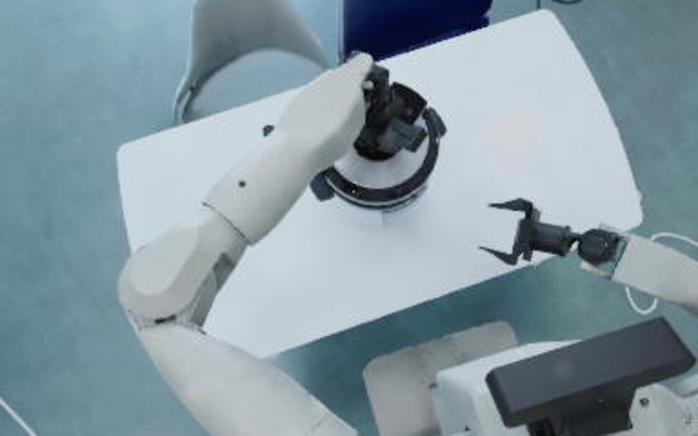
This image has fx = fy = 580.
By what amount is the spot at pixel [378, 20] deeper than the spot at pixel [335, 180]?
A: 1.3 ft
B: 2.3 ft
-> B
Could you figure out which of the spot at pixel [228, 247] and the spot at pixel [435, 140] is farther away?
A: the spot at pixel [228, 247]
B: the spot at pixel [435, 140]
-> B
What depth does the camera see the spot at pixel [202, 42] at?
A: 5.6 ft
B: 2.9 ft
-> A
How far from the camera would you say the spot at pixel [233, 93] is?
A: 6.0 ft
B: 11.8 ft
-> A
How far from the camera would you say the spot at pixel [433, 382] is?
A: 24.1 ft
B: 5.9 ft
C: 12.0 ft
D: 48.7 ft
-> B
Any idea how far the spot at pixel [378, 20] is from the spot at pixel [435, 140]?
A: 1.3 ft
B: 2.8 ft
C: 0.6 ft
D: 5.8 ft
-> B
